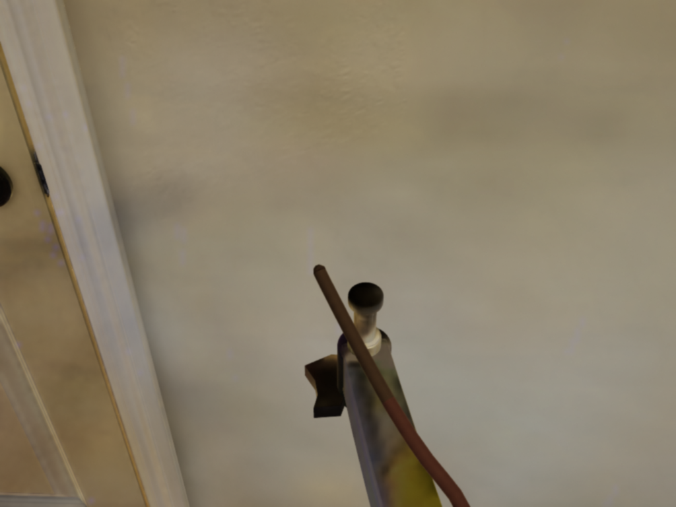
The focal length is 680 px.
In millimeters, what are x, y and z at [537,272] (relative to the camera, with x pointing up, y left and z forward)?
(-22, -235, 807)

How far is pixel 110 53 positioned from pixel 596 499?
1.00 meters

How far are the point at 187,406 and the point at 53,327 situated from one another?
0.22 m

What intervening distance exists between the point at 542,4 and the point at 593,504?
34.05 inches

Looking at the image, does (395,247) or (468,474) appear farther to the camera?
(468,474)

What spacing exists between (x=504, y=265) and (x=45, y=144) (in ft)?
1.70

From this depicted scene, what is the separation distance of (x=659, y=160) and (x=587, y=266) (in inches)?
5.97

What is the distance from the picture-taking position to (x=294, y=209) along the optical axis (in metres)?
0.76

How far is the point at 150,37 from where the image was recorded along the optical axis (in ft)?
2.07

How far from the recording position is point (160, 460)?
105.7cm

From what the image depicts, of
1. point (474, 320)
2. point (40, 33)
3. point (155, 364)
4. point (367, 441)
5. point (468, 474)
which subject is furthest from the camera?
point (468, 474)

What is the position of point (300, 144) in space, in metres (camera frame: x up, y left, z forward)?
(0.112, 0.039, 0.701)

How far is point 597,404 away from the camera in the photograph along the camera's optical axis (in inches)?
37.96

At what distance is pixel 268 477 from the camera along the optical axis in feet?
3.62

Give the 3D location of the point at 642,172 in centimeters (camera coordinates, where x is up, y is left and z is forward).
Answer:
(8.4, -31.8, 71.4)

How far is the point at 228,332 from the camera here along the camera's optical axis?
0.89 meters

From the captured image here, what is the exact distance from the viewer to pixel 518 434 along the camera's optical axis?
1.01 m

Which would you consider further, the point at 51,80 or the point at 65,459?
the point at 65,459

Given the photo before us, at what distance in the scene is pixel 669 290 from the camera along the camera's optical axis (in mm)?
820

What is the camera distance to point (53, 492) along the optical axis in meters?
1.16

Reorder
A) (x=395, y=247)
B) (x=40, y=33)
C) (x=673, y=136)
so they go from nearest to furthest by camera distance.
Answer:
(x=40, y=33), (x=673, y=136), (x=395, y=247)

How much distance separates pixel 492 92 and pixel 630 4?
13.8 cm

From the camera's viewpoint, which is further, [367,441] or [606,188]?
[606,188]
